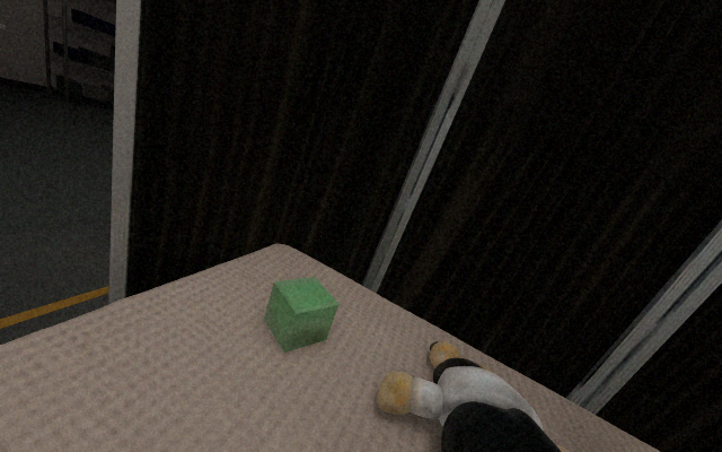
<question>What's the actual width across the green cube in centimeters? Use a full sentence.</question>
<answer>The green cube has a width of 8.2 cm.</answer>
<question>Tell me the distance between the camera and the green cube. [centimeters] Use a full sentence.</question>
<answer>The distance from the camera to the green cube comes out to 26.4 cm.</answer>
